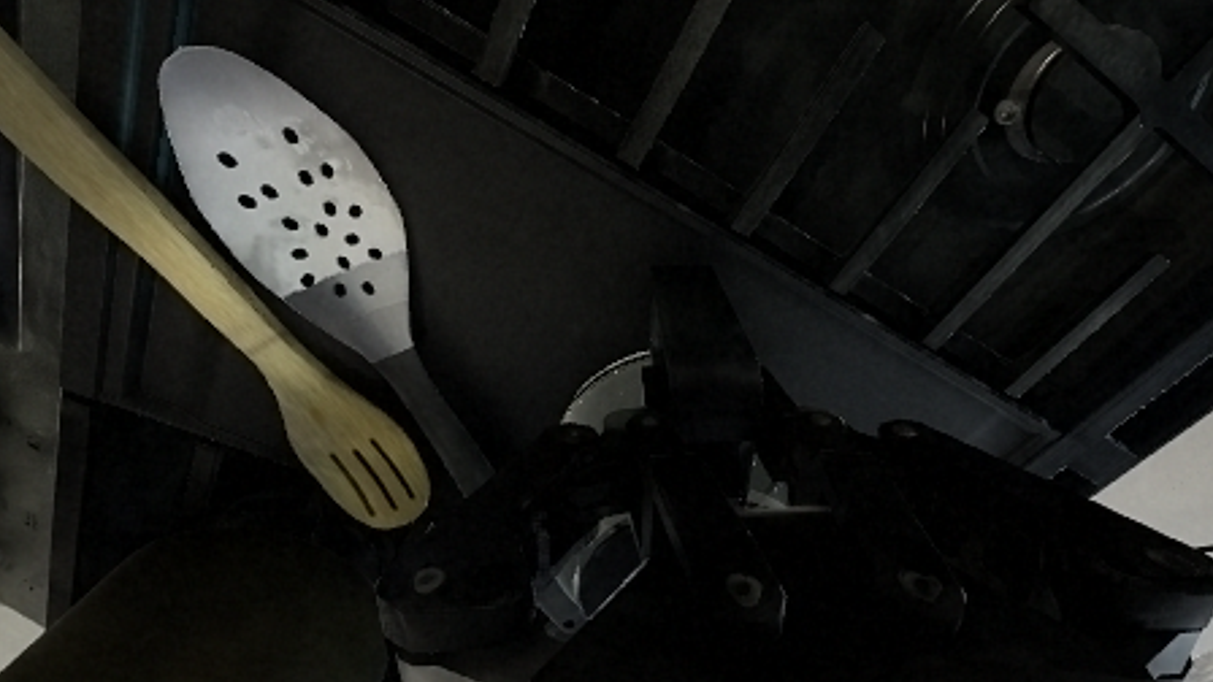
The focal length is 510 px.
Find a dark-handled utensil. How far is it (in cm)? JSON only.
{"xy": [204, 98], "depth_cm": 18.3}
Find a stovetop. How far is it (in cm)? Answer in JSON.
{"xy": [69, 594], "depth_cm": 32.8}
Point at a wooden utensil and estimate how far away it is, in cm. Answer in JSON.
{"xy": [372, 464], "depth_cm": 27.1}
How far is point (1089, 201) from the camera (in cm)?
26.3
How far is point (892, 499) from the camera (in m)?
0.091
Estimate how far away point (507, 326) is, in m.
0.248
